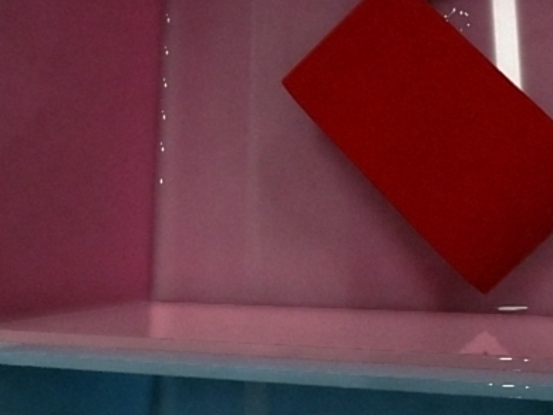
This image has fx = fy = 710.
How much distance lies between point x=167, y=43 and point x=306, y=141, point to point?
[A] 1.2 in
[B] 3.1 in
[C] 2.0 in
C

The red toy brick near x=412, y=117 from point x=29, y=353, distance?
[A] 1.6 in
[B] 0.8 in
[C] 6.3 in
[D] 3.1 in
D

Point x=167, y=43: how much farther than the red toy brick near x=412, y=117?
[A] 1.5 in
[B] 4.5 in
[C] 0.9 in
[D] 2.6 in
D

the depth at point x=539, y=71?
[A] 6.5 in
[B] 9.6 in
A

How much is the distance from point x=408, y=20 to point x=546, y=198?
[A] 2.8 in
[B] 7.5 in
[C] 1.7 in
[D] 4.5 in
C

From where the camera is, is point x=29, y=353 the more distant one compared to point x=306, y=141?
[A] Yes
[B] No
B

